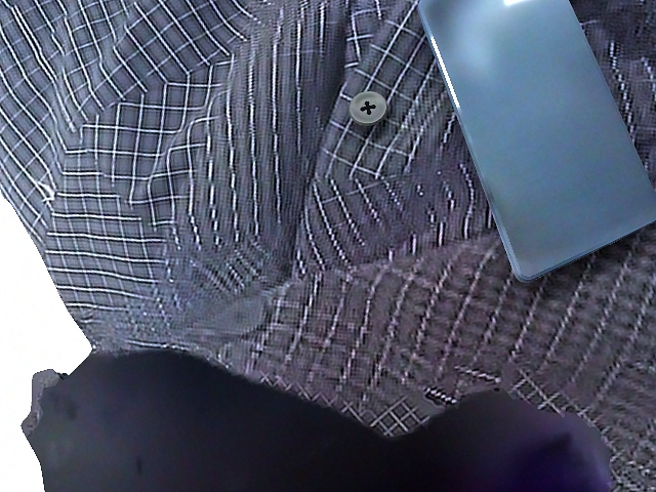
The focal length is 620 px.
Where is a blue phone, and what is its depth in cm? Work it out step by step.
Position in the image: (543, 101)
Opposite edges: (466, 144), (610, 91)
Size in the image = √((610 - 466)² + (144 - 91)²) = 153 px
Actual size ≈ 6.7 cm
Depth = focal length · actual size / size in the image = 620 · 6.7 / 153 = 27.2 cm
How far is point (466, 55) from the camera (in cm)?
29.6
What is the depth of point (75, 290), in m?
0.42
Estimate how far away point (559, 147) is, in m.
0.28
